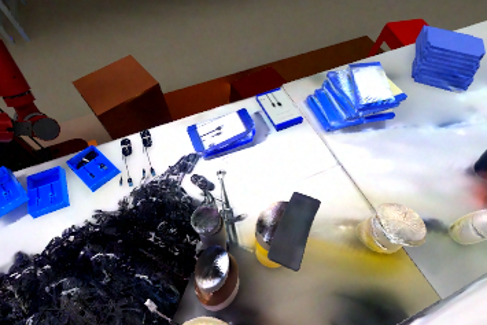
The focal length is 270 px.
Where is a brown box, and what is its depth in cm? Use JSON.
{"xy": [126, 109], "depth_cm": 130.8}
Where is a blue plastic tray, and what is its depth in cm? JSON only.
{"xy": [7, 192], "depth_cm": 75.3}
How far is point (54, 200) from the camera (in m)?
0.78
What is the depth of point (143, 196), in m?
0.79
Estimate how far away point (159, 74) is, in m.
2.25
